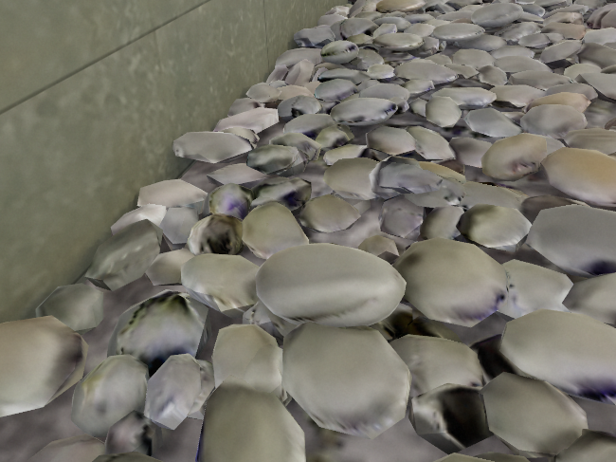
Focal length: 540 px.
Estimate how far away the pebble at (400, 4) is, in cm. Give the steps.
Real size ≈ 4.5 cm
Edge pixels: (376, 6), (426, 3)
Apparent size = √((426 - 376)² + (6 - 3)²) = 50 px
Depth = focal length · real size / apparent size = 540 · 4.5 / 50 = 48.6 cm
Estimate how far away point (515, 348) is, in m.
0.166
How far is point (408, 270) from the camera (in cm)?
19.9
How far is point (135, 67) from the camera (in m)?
0.254
